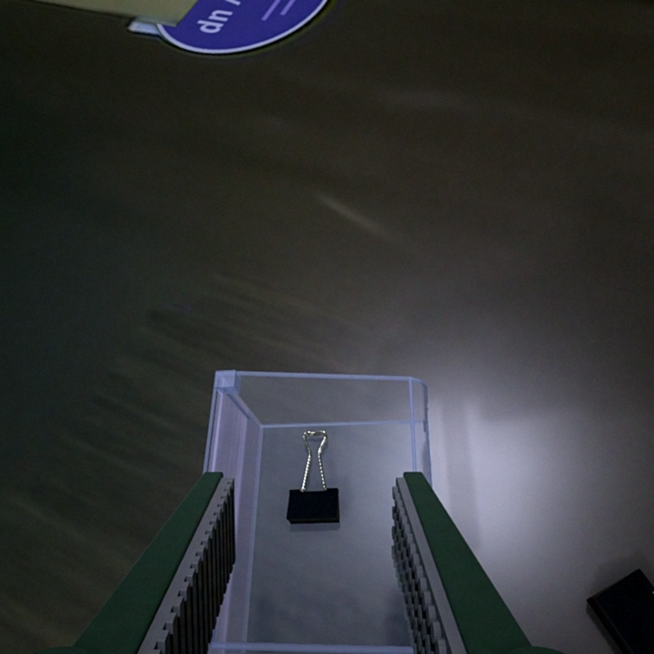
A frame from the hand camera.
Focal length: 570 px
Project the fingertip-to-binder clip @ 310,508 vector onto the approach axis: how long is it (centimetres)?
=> 6.9
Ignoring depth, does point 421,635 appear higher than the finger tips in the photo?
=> No
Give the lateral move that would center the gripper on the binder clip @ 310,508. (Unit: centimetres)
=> 0.3 to the left
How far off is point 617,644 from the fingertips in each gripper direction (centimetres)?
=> 9.9 to the right, then 6.1 down, then 3.7 forward
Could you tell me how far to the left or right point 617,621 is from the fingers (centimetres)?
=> 9.5 to the right
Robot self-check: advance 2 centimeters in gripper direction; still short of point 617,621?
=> Yes
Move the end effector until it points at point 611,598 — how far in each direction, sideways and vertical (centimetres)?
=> 9.5 to the right, then 4.4 down
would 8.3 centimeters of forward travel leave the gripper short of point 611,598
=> No
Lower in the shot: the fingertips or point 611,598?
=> Point 611,598
